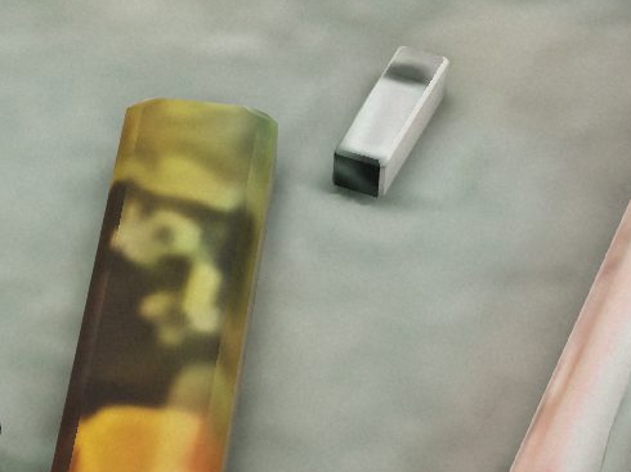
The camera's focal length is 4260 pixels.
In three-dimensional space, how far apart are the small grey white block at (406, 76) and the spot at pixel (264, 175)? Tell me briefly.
Approximately 2.8cm.
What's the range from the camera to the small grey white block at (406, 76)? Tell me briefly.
The small grey white block at (406, 76) sits about 51.2cm away.
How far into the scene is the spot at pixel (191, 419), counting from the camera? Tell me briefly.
Approximately 46.0cm.
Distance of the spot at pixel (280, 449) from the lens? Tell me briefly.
Around 47.1cm.
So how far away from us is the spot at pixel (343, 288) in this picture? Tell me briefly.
Around 49.1cm.
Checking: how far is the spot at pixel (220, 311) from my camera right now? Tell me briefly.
Approximately 47.3cm.
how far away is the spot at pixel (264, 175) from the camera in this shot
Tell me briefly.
Maybe 49.3cm.
